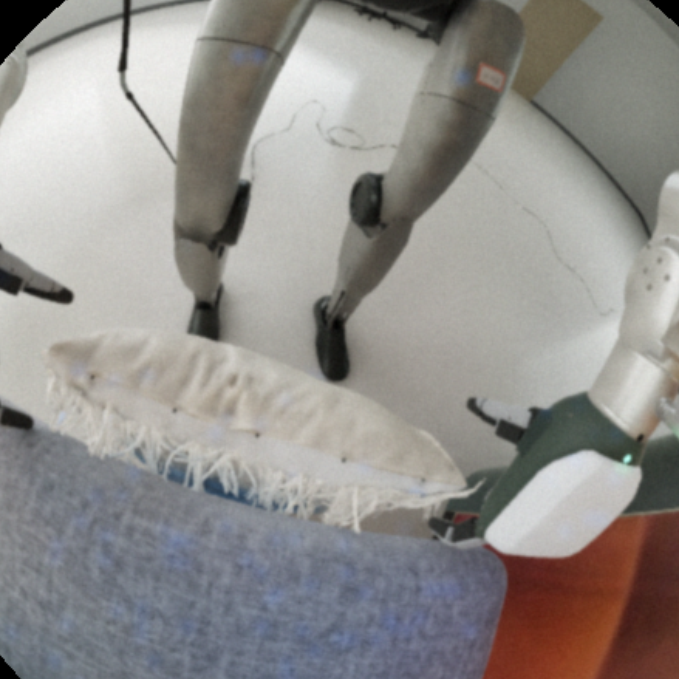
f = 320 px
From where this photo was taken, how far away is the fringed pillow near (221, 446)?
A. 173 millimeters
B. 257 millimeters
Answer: B.
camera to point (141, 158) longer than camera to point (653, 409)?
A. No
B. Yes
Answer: B.
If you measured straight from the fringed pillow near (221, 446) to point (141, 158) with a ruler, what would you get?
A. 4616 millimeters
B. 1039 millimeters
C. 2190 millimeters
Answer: B.
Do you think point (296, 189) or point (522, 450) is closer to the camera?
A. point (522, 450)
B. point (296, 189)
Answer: A.
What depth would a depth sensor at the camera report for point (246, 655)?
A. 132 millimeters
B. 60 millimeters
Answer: A.
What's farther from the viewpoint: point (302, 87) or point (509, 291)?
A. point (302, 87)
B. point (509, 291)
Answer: A.
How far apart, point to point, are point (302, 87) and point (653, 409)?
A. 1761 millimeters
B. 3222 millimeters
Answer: A.
